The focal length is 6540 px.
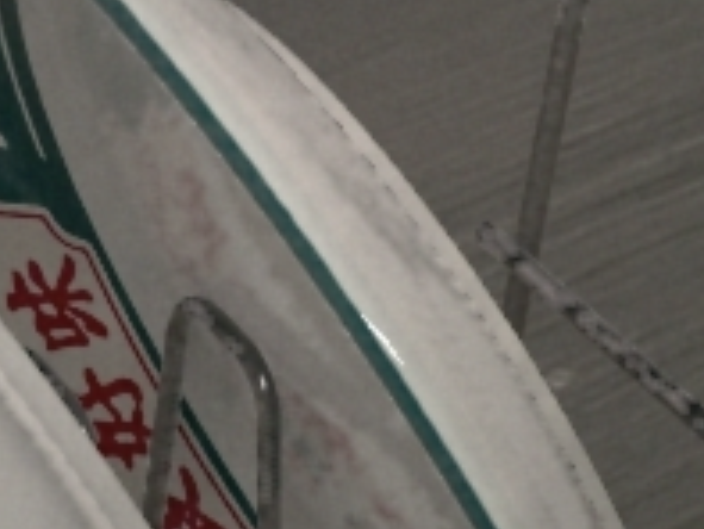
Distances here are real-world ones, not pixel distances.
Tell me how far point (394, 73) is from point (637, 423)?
0.110 metres

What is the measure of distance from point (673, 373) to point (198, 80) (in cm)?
29.7

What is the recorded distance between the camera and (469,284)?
2.455 ft

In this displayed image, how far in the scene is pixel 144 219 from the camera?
85.2 centimetres

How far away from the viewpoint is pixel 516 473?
2.321 feet

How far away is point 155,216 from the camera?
2.781 feet

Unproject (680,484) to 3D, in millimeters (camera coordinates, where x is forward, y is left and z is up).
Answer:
(969, -49, -33)

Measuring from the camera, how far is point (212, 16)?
0.727 m

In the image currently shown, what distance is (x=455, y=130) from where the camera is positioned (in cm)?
105.6

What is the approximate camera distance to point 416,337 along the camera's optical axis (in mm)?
704

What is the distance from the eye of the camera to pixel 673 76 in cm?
107.2

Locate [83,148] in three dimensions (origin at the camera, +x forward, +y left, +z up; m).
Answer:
(0.852, 0.035, 0.015)

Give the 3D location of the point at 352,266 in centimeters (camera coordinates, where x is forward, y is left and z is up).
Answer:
(70.2, 0.0, 0.0)

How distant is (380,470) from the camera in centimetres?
81.6
